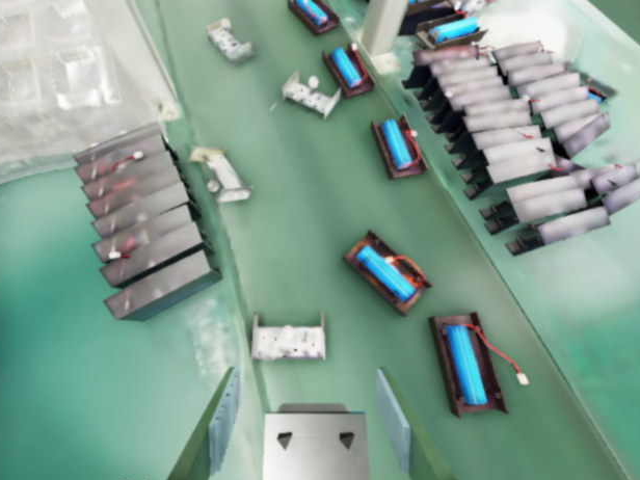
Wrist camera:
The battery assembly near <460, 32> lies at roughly 36.9 cm from the camera.
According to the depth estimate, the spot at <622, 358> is 29.9 cm from the camera.
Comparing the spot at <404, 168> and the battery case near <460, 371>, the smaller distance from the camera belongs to the battery case near <460, 371>.
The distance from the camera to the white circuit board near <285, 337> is 24.5 cm.
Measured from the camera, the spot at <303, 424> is 7.3 cm away.
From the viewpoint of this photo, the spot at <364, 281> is 30.1 cm away.
